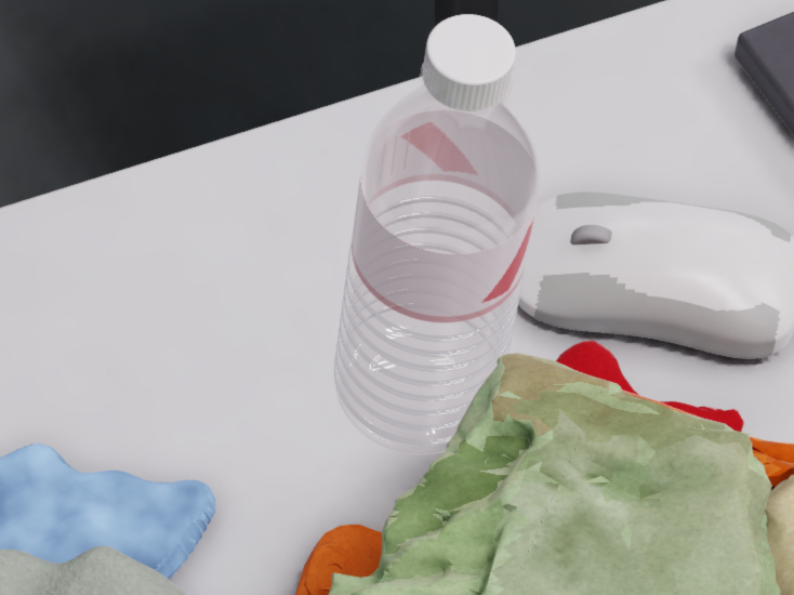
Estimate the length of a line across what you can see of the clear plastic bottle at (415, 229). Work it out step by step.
Real size ≈ 6.3 cm
Endpoints: (354, 219), (527, 248)
Size in the image = √((527 − 354)² + (248 − 219)²) = 175 px
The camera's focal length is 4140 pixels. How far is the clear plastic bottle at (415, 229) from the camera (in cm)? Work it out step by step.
Depth = focal length × real size ÷ size in the image = 4140 × 6.3 ÷ 175 = 149.0 cm
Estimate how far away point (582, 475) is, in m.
1.457
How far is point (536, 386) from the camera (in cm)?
149.5
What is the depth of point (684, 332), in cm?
160.8
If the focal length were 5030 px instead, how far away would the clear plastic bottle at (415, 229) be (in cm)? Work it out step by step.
Depth = focal length × real size ÷ size in the image = 5030 × 6.3 ÷ 175 = 181.1 cm
